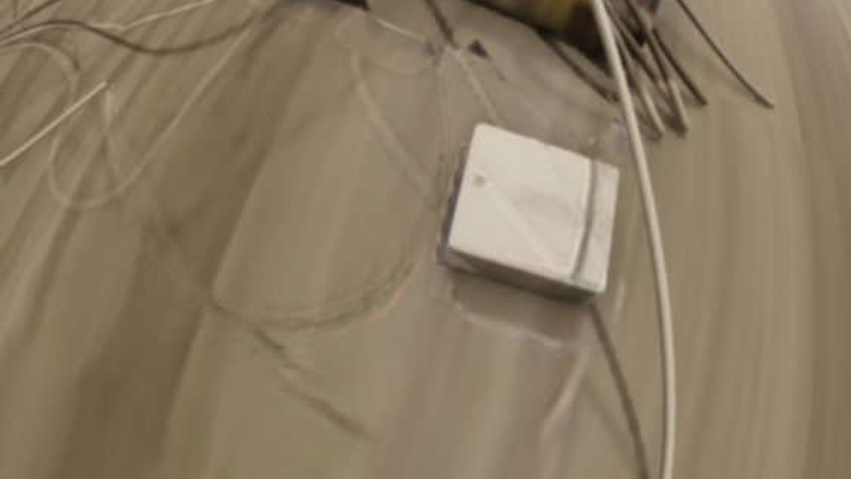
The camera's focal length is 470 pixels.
Before I do anything, I need to know how wide the white square box is. I need it in cm. Roughly 5.6 centimeters.
